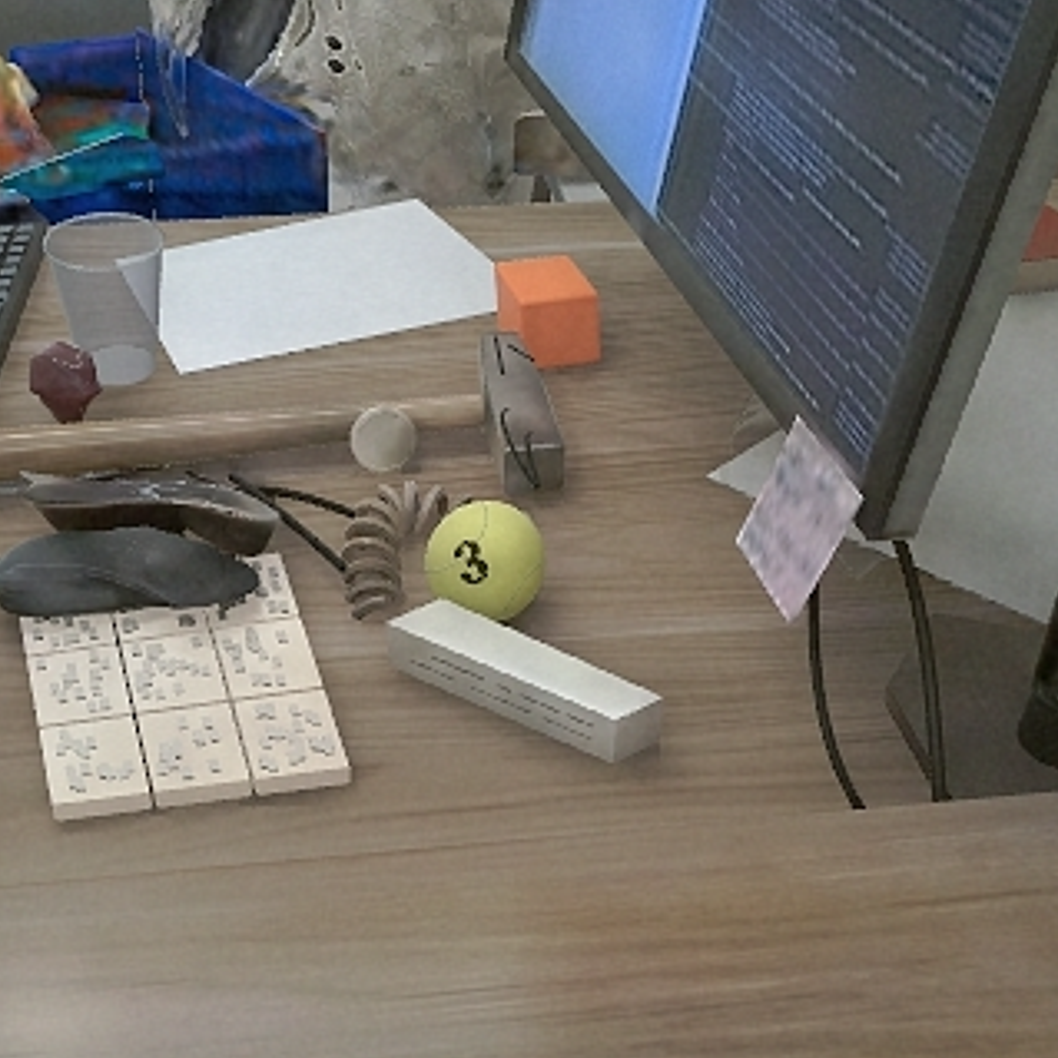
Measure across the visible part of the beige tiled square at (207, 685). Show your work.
Physical size ≈ 14.7 cm
Edges: (36, 715), (317, 667)
Size in pixels = √((317 − 36)² + (715 − 667)²) = 285 px
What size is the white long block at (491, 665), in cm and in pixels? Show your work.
Physical size ≈ 15.4 cm
Edges: (389, 620), (659, 740)
Size in pixels = √((659 − 389)² + (740 − 620)²) = 295 px
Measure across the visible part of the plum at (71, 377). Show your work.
Physical size ≈ 4.2 cm
Edges: (43, 402), (92, 360)
Size in pixels = √((92 − 43)² + (402 − 360)²) = 65 px
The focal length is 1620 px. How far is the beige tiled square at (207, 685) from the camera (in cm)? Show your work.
Depth = focal length × physical size / size in pixels = 1620 × 14.7 / 285 = 83.6 cm
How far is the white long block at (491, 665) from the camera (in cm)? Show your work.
Depth = focal length × physical size / size in pixels = 1620 × 15.4 / 295 = 84.6 cm
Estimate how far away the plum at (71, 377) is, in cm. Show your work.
Depth = focal length × physical size / size in pixels = 1620 × 4.2 / 65 = 104.7 cm
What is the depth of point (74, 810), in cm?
78.3
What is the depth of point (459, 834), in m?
0.777
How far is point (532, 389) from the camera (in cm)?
105.3
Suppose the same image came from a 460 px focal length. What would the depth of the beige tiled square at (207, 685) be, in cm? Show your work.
Depth = focal length × physical size / size in pixels = 460 × 14.7 / 285 = 23.7 cm
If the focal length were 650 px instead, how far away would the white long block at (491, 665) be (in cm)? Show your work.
Depth = focal length × physical size / size in pixels = 650 × 15.4 / 295 = 33.9 cm
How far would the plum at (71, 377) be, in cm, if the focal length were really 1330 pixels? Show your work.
Depth = focal length × physical size / size in pixels = 1330 × 4.2 / 65 = 85.9 cm
